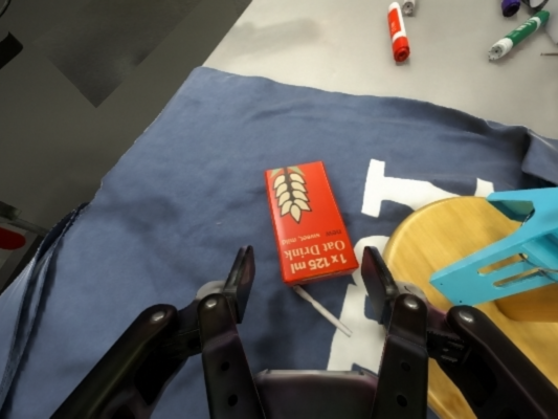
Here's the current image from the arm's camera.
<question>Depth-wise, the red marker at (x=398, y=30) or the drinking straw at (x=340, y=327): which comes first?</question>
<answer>The drinking straw</answer>
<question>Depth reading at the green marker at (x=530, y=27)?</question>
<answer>24.4 cm</answer>
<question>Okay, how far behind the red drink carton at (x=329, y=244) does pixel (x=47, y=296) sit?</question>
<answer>4.4 cm</answer>
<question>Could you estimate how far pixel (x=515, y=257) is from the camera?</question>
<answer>13.7 cm</answer>
